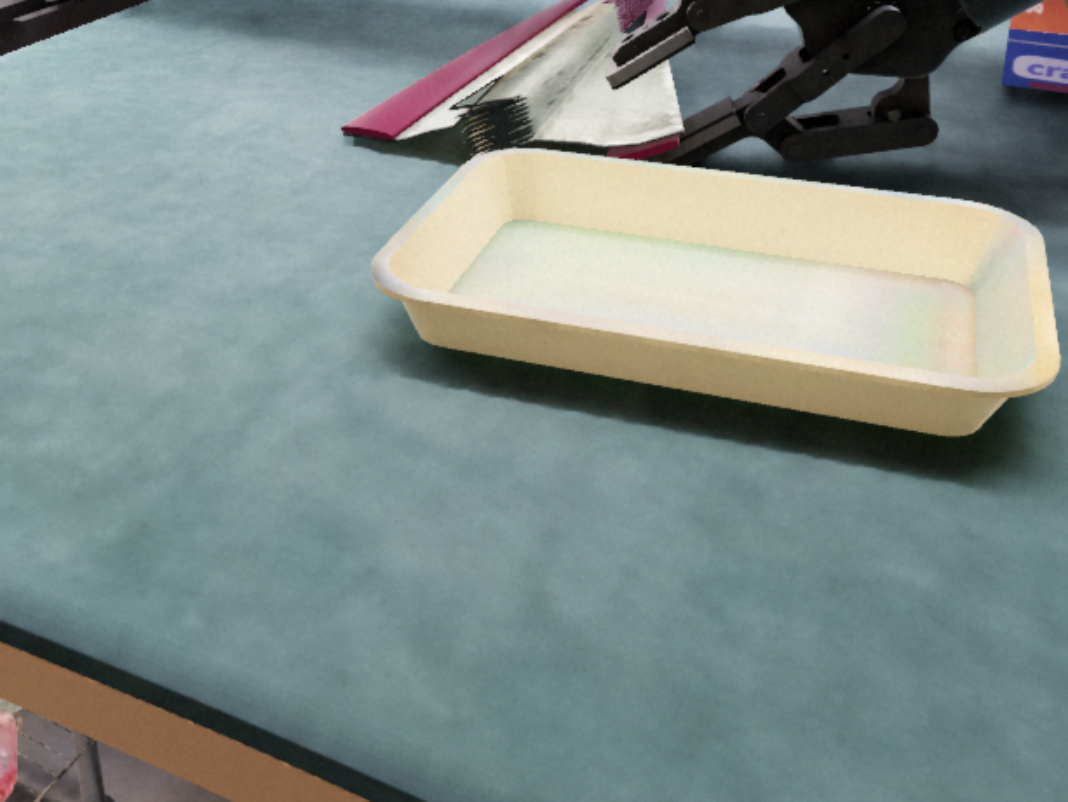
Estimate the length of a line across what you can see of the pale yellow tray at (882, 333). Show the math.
True size: about 19.1 cm
Opposite edges: (407, 221), (1057, 336)
Apparent size = sqrt((1057 - 407)^2 + (336 - 221)^2) = 660 px
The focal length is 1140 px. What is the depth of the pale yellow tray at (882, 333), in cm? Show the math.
Distance from the camera = focal length * true size / apparent size = 1140 * 19.1 / 660 = 33.0 cm
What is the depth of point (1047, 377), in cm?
28.5
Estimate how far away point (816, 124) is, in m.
0.472
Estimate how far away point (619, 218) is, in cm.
41.7
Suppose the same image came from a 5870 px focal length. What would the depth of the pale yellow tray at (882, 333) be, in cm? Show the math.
Distance from the camera = focal length * true size / apparent size = 5870 * 19.1 / 660 = 169.9 cm
